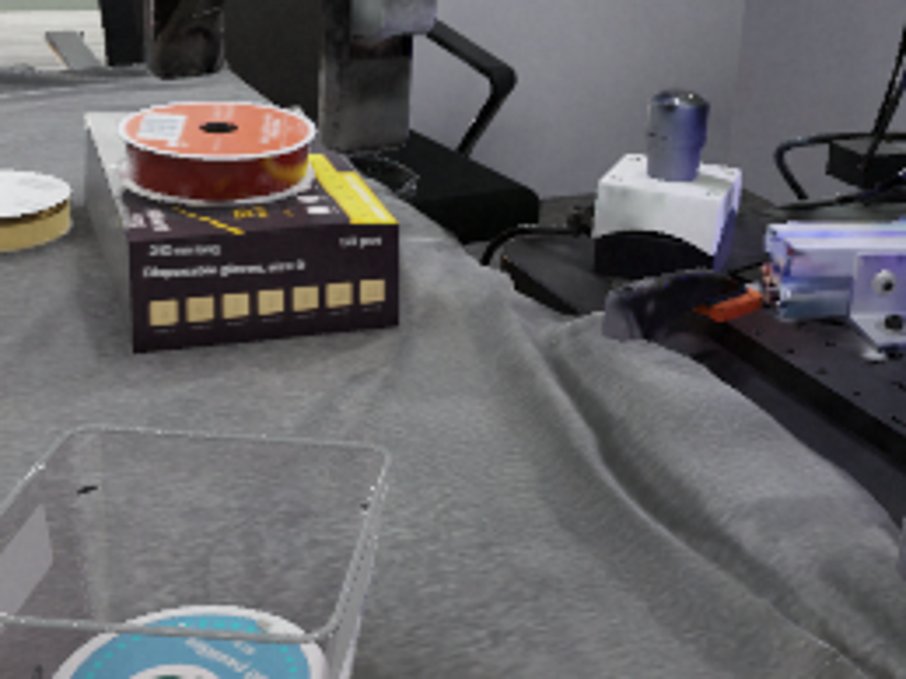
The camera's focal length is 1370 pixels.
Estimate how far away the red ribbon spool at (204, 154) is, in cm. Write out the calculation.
Real size: about 8.9 cm
Opposite edges: (126, 154), (307, 154)
Size in pixels = 307 - 126 = 181 px
Distance = focal length * real size / size in pixels = 1370 * 8.9 / 181 = 67.4 cm
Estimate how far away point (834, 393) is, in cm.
63.7
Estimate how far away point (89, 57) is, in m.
1.742
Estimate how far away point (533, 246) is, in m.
0.836
